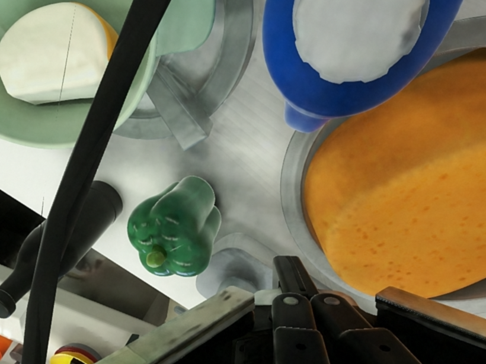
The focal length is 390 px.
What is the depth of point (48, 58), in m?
0.164
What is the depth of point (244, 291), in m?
0.121
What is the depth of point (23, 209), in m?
1.290
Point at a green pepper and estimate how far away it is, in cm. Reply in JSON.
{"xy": [183, 226], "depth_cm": 19.9}
